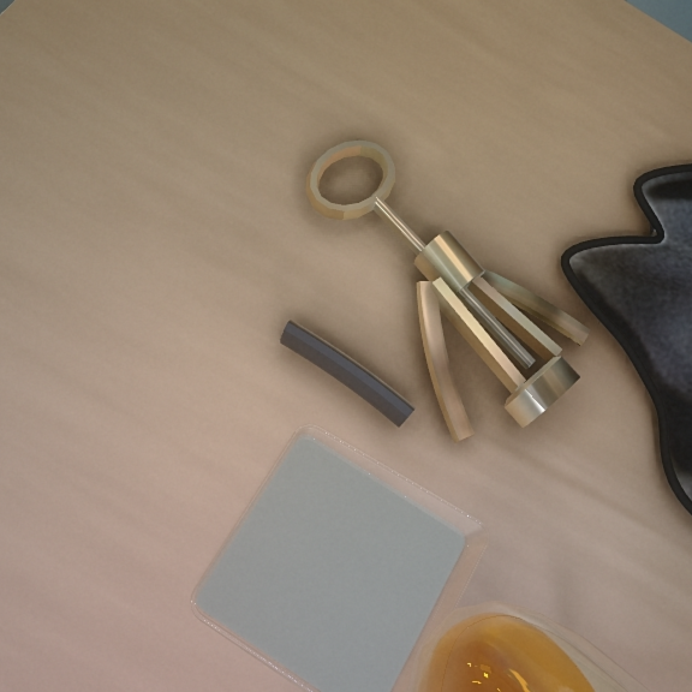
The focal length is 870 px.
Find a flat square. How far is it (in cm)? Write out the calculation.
Pixel: (370, 544)
Edges: (279, 675), (400, 473)
Span in the image = √((400 - 279)² + (675 - 473)²) = 235 px
Real span ≈ 9.0 cm
Depth = focal length × real span / span in the image = 870 × 9.0 / 235 = 33.3 cm
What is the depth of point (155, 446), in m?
0.360
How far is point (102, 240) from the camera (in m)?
0.386
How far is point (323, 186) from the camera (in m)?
0.420
